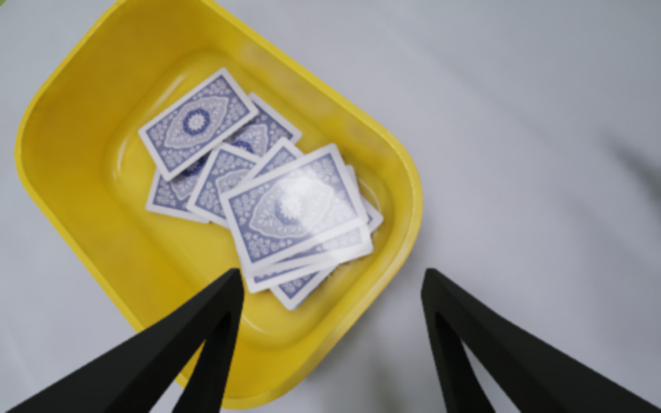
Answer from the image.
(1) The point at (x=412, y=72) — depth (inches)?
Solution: 8.2
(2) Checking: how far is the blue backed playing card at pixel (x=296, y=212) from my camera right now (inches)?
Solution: 7.4
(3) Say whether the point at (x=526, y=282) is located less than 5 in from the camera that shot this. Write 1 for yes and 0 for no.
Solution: 0
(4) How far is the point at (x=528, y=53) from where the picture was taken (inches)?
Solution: 7.7
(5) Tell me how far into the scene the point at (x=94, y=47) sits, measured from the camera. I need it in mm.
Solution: 194
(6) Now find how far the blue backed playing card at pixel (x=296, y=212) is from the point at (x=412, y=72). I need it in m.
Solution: 0.131
